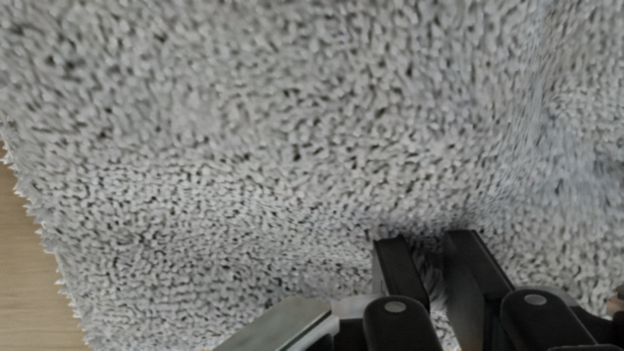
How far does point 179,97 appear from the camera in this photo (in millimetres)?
146

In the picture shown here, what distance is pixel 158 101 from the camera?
0.477 feet

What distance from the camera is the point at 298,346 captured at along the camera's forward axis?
0.369 ft

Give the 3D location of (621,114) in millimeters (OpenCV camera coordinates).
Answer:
(80, -16, 178)

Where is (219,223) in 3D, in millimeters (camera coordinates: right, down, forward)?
(-23, 12, 170)

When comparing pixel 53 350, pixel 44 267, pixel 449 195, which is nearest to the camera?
pixel 449 195

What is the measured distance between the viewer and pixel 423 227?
0.543 feet

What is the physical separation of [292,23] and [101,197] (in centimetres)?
6.1

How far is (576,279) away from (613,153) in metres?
0.035

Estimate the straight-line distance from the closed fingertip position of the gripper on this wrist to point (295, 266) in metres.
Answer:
0.034

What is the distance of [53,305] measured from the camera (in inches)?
8.64

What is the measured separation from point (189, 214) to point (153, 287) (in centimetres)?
2.6

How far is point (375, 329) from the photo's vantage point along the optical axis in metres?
0.119

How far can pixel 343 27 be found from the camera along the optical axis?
5.52 inches

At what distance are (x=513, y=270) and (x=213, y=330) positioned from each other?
0.267 ft

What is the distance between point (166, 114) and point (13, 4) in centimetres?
3.6

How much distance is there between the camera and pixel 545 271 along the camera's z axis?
0.180 m

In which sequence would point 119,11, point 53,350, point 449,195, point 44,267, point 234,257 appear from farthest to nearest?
point 53,350 → point 44,267 → point 234,257 → point 449,195 → point 119,11

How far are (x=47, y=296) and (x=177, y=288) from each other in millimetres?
60

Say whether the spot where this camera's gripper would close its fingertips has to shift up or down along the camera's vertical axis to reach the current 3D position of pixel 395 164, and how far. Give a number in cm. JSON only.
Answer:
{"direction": "up", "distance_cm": 2.5}

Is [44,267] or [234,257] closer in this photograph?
[234,257]

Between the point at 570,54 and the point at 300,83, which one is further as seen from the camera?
the point at 570,54

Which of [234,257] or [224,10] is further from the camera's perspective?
[234,257]

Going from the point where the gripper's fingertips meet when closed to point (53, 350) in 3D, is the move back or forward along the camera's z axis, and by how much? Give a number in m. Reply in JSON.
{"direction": "forward", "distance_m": 0.061}

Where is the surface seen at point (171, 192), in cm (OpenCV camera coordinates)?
(-3.3, 0.4, 16.2)

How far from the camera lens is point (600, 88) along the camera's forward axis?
17.3cm

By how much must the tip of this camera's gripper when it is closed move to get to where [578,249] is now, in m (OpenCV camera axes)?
(0.041, -0.004, 0.006)
